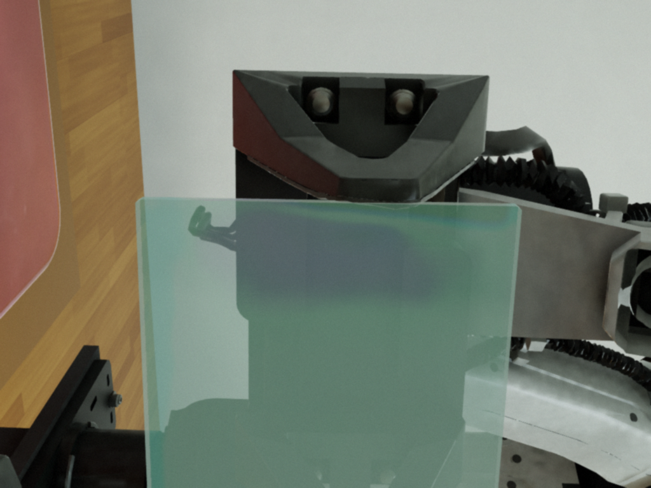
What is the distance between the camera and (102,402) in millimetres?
561

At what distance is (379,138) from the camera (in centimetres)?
18.5

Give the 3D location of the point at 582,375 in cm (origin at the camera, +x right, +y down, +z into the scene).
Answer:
(13.8, 7.1, 38.9)

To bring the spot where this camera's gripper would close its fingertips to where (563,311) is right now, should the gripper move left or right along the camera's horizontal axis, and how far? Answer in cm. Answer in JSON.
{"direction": "right", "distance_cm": 7.0}

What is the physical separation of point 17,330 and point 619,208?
1724 mm

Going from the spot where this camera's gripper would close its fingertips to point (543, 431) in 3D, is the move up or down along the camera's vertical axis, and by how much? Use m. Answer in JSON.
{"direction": "down", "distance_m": 0.067}

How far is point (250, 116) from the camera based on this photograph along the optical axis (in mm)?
177

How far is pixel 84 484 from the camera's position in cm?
46.7

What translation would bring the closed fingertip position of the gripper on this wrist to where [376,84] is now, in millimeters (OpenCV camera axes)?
(11, -75, 80)

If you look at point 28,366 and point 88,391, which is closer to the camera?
point 88,391

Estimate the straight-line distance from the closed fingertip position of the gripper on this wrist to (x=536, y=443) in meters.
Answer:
0.331

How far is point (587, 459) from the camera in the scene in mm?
411

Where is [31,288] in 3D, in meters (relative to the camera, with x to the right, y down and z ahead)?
(-0.732, 0.112, 1.805)

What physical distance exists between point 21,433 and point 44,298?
1.482 metres

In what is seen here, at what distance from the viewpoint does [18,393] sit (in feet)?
5.753

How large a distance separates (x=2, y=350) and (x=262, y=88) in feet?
5.480

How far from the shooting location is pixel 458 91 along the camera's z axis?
0.596 ft

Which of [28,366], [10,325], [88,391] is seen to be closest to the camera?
[88,391]

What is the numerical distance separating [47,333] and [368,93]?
1.912 m

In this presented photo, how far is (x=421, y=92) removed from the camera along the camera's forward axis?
188 millimetres

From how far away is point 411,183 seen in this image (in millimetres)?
128

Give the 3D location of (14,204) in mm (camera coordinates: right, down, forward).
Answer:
(-181, -23, 422)

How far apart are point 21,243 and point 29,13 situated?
5.40 inches

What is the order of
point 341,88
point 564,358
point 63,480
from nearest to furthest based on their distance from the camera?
point 341,88
point 564,358
point 63,480

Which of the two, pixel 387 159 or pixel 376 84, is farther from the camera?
pixel 376 84

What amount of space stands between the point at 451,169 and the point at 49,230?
0.380 m

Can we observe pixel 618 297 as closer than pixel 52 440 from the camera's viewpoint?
Yes
